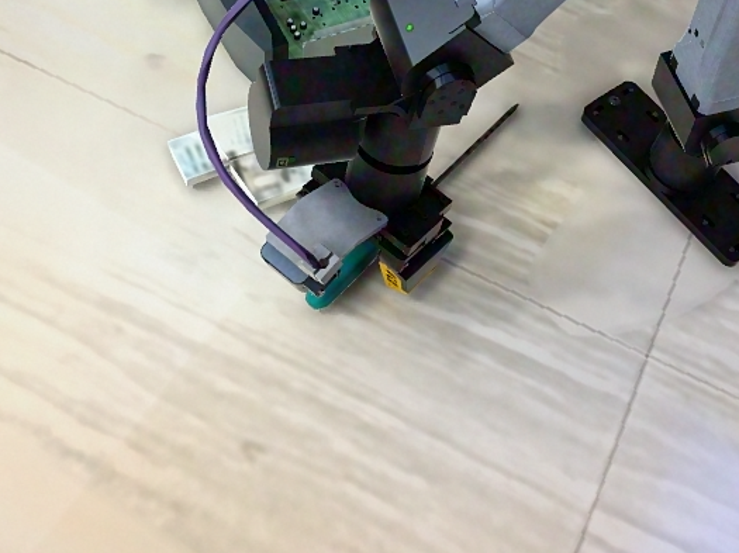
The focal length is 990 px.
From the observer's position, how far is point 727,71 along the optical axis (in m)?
0.691

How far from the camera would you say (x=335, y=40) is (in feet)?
2.859

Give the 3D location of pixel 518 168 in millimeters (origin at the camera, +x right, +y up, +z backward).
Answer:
(134, 97, -873)

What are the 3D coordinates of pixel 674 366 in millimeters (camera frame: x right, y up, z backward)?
(251, -74, -796)

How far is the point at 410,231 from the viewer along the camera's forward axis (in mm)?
719

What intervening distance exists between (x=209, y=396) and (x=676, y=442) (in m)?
0.360

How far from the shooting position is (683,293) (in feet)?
2.717

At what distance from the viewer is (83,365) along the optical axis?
2.486 ft

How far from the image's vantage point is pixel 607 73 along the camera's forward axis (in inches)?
36.78

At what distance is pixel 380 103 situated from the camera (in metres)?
0.614

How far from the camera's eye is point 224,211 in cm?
82.7

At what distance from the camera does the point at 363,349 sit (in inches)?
30.74

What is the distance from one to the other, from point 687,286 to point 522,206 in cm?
15.9

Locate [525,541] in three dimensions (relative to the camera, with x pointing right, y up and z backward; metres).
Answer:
(0.114, -0.192, -0.722)
